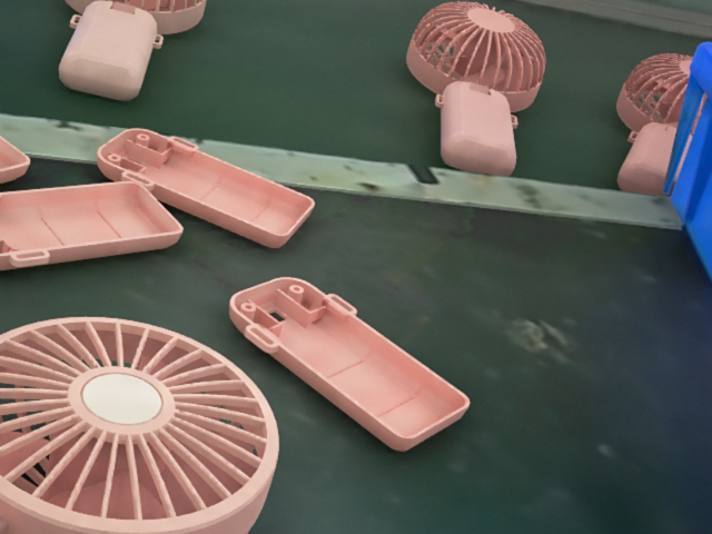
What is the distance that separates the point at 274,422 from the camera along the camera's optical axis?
0.328 meters

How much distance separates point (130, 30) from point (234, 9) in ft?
0.503

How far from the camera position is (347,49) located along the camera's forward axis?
0.769 meters

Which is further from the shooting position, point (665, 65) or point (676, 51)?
point (676, 51)

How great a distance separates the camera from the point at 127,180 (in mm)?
490

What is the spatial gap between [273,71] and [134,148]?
0.196m

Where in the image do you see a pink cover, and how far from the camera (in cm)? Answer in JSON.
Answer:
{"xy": [395, 381], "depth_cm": 43.3}

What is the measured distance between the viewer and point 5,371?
0.336m

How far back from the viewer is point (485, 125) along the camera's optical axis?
25.94 inches

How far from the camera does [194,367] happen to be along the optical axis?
0.354m

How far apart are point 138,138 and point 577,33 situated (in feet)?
1.736

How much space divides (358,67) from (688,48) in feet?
1.287

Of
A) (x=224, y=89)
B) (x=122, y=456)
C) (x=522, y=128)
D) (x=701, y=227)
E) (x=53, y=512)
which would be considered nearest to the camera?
(x=53, y=512)

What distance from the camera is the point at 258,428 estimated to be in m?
0.337

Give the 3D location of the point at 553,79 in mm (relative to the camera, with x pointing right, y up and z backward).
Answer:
(142, 134, -834)

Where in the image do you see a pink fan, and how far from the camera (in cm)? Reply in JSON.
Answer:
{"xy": [493, 51], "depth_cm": 73.9}

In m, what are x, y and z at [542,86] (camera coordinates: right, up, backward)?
(0.131, 0.127, -0.814)

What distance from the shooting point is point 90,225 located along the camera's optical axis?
468 millimetres

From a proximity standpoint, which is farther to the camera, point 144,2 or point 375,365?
point 144,2
